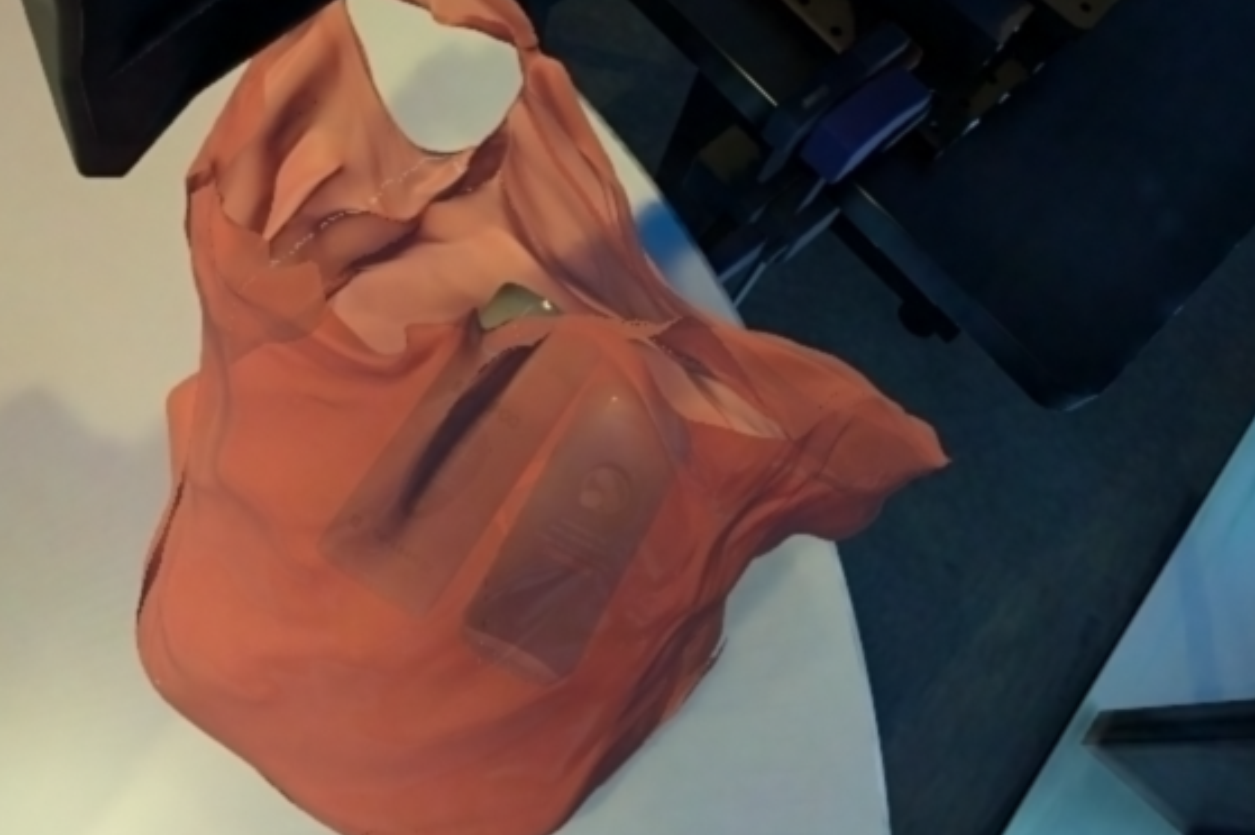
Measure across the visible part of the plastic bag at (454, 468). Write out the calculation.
Real size ~ 22.1 cm
Edges: (186, 194), (683, 702)
Size in the image = sqrt((683 - 186)**2 + (702 - 194)**2) = 711 px
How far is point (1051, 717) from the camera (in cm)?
151.1
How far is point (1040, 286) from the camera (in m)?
0.556
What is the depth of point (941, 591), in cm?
154.7
